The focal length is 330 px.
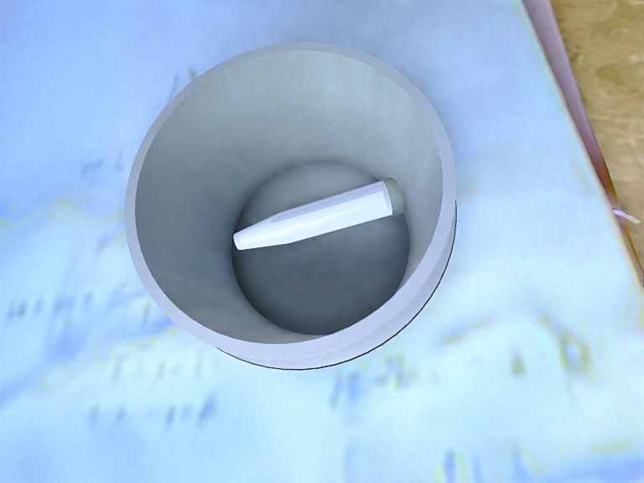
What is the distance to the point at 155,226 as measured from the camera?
0.205 ft

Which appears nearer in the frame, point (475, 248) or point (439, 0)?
point (475, 248)

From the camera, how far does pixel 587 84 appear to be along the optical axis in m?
0.109

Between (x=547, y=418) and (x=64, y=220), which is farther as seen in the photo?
(x=64, y=220)

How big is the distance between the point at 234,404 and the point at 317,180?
2.72 inches

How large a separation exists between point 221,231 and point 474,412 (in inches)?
3.16

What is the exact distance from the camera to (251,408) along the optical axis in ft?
0.295

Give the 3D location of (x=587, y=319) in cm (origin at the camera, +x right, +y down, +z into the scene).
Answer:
(6.5, 1.9, 8.0)

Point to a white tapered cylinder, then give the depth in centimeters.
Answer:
[366, 199], 8.7 centimeters

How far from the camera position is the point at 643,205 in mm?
97

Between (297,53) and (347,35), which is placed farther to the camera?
(347,35)

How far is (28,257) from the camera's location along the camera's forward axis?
112mm

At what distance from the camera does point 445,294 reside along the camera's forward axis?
8.8cm

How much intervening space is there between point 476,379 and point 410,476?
2.8 centimetres

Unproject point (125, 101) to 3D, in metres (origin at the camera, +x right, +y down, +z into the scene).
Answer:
(-0.074, -0.053, 0.123)

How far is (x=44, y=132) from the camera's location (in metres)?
0.124

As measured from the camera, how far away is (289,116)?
81mm

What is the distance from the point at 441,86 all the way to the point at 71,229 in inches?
5.24
